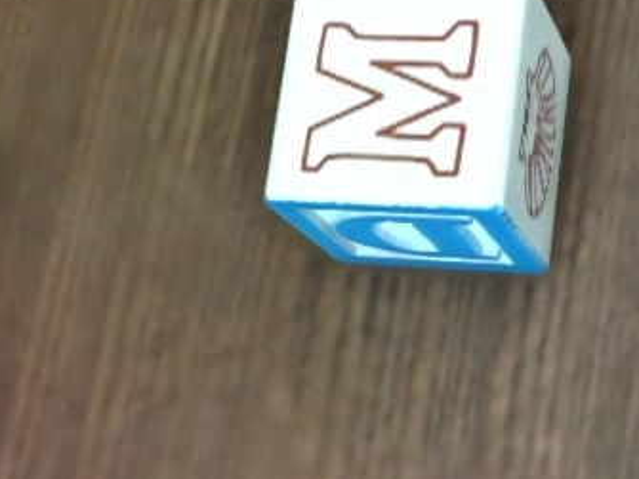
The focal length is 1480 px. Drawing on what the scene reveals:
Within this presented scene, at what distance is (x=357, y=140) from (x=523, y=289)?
0.035 m

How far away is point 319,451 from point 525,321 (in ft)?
0.107

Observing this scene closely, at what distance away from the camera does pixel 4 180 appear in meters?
0.229

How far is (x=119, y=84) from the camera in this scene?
227mm

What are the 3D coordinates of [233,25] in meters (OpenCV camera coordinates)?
(-0.013, -0.032, 0.223)

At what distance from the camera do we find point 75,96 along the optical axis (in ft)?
0.752

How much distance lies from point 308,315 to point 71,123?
0.052 m

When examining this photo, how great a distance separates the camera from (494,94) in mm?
173

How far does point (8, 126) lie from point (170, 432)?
0.058 m

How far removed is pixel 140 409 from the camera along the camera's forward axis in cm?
21.1

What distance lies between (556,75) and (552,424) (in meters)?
0.045

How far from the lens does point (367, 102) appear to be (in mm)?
178

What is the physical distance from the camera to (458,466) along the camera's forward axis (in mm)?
193

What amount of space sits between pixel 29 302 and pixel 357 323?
5.2cm

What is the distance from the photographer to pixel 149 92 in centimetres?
22.5

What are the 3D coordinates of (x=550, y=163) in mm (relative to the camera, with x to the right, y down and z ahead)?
(30, -10, 193)

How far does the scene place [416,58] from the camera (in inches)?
7.00

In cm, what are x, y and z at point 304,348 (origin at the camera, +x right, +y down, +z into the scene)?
(-0.2, 1.5, 20.5)
